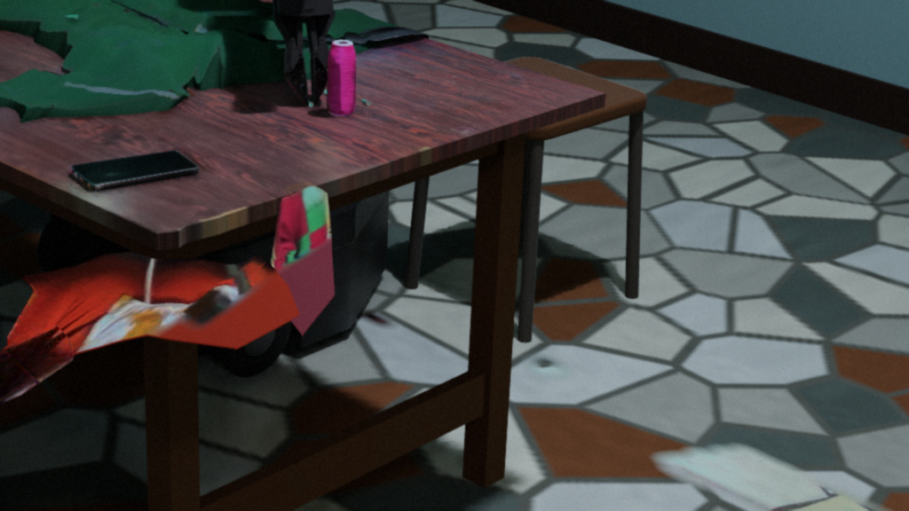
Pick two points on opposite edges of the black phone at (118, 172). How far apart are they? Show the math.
True size ≈ 15.3 cm
Opposite edges: (77, 179), (193, 162)
Size in pixels = sqrt((193 - 77)^2 + (179 - 162)^2) = 117 px
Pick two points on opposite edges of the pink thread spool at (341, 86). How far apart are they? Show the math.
True size ≈ 10.8 cm
Opposite edges: (341, 40), (341, 116)
Size in pixels = 116 - 40 = 76 px
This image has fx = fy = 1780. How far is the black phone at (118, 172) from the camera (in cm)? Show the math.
Distance = focal length * true size / size in pixels = 1780 * 15.3 / 117 = 232.8 cm
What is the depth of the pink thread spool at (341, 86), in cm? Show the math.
Distance = focal length * true size / size in pixels = 1780 * 10.8 / 76 = 252.9 cm
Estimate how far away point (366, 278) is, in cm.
351.9
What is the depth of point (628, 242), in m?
3.63
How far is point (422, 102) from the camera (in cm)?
262.3
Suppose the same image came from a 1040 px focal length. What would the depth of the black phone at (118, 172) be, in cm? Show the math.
Distance = focal length * true size / size in pixels = 1040 * 15.3 / 117 = 136.0 cm
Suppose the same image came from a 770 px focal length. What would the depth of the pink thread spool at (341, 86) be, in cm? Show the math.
Distance = focal length * true size / size in pixels = 770 * 10.8 / 76 = 109.4 cm
